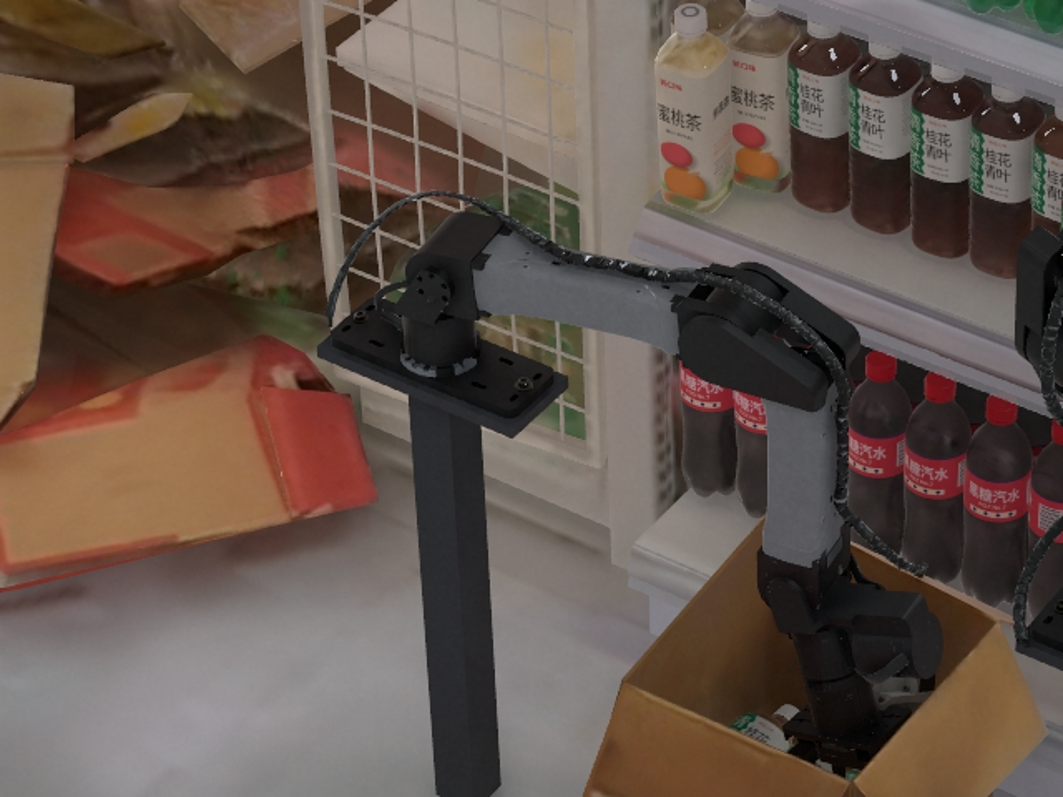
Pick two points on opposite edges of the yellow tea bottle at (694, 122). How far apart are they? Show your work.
Actual size ≈ 6.8 cm
Edges: (657, 124), (732, 121)
Apparent size = sqrt((732 - 657)^2 + (124 - 121)^2) = 75 px
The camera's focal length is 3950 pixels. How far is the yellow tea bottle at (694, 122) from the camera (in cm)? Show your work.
Distance = focal length * actual size / apparent size = 3950 * 6.8 / 75 = 358.1 cm
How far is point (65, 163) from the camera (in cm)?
426.2
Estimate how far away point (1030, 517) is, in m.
3.650
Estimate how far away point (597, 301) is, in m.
3.266
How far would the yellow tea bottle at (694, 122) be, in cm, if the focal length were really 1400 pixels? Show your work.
Distance = focal length * actual size / apparent size = 1400 * 6.8 / 75 = 126.9 cm
